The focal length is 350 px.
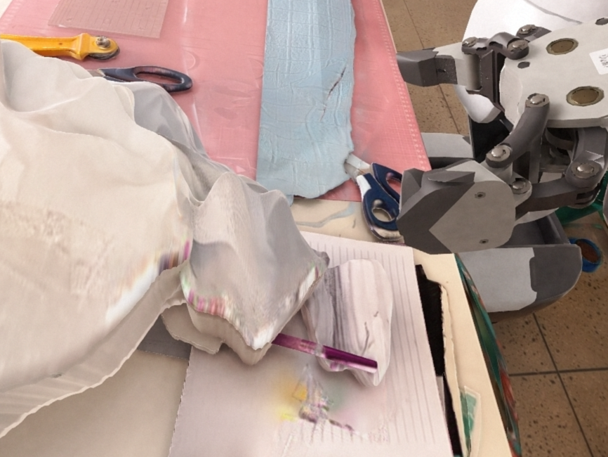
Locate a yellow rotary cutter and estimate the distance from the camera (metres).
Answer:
[109,48], 0.455 metres

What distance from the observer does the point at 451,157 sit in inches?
42.88

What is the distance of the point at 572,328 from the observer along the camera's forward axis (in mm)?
1308

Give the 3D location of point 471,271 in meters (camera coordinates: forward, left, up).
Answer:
(0.904, -0.427, -0.109)

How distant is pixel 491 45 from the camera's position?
19.4cm

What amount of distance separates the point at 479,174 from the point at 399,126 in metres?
0.391

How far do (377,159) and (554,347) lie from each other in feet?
3.993

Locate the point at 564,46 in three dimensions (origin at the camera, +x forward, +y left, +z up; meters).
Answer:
(0.174, -0.130, 0.091)

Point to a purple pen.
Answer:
(352, 359)

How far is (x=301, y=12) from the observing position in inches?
23.16

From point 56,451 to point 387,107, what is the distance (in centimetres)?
53.7

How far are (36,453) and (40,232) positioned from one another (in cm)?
21.5

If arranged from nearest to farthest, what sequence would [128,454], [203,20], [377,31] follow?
1. [128,454]
2. [203,20]
3. [377,31]

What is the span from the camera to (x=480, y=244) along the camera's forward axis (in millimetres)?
182

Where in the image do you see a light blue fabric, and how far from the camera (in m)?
[289, 146], 0.433 m

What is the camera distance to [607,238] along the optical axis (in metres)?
1.562

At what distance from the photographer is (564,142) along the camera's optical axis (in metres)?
0.165

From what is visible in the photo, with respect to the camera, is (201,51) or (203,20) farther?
(203,20)

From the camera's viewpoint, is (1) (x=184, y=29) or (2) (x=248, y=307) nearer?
(2) (x=248, y=307)

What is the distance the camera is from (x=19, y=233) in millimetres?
144
